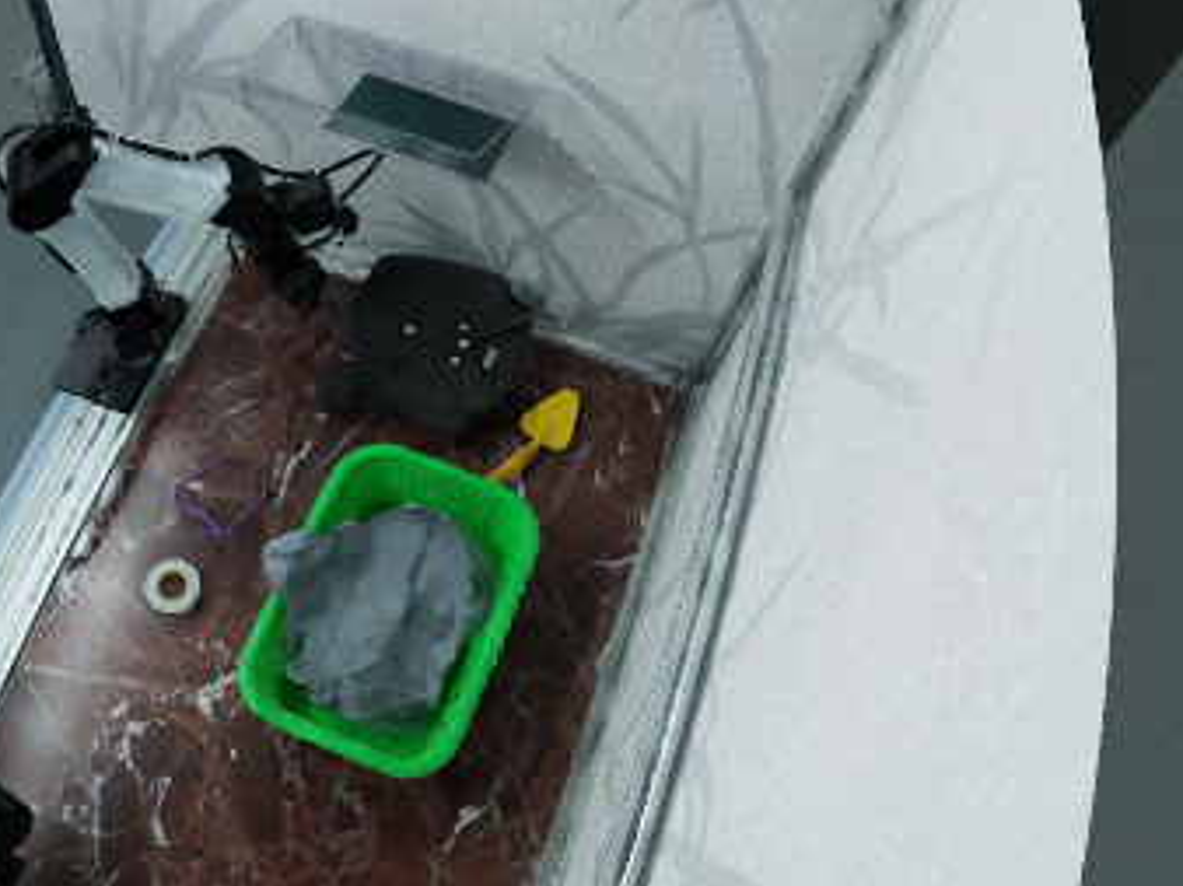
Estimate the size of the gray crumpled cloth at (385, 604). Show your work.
Real size ≈ 26.5 cm
Opposite edges: (368, 522), (414, 735)
Size in the image = √((414 − 368)² + (735 − 522)²) = 218 px
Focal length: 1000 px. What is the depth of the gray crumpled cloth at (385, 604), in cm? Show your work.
Depth = focal length × real size / size in the image = 1000 × 26.5 / 218 = 121.6 cm
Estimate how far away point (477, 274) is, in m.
1.383
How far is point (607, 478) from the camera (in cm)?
134.9
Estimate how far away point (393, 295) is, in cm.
136.1
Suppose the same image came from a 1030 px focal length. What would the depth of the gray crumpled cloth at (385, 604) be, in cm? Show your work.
Depth = focal length × real size / size in the image = 1030 × 26.5 / 218 = 125.2 cm
